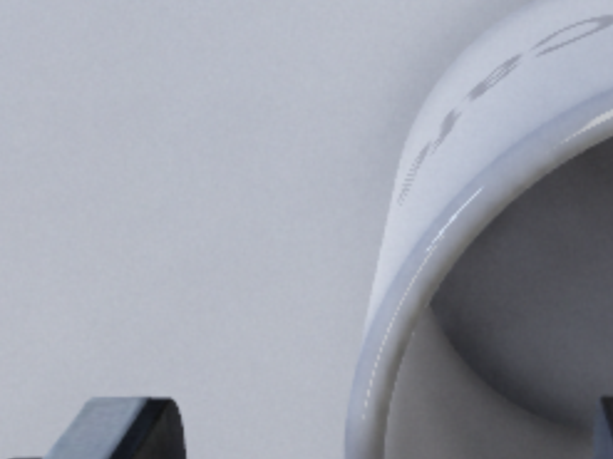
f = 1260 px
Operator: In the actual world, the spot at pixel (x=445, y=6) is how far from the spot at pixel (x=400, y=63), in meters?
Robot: They're about 0.012 m apart.
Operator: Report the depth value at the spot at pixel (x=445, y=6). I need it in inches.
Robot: The depth is 8.0 in.
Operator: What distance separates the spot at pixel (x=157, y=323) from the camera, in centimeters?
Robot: Maybe 22.3 cm.
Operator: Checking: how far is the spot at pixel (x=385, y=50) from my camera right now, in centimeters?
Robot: 20.6 cm or so.
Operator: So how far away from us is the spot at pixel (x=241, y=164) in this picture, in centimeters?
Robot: 21.3 cm.
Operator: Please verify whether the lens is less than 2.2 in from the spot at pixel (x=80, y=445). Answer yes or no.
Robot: no
